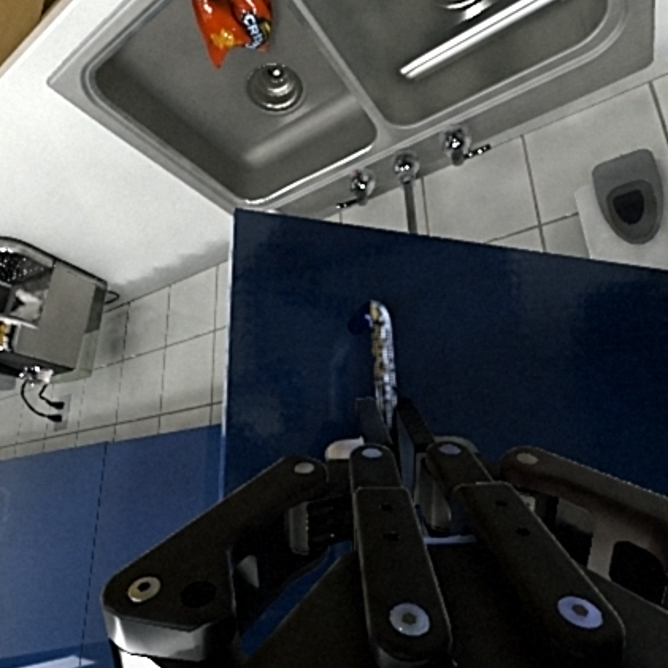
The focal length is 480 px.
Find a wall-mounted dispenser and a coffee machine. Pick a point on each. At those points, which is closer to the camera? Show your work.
Wall-mounted dispenser: at (630, 184), depth ~ 68.0 cm
Coffee machine: at (42, 310), depth ~ 123.8 cm
Comparison: 68.0 < 123.8
Closer: wall-mounted dispenser
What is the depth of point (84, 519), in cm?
78.2
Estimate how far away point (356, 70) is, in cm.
80.4
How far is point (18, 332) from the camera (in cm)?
116.8
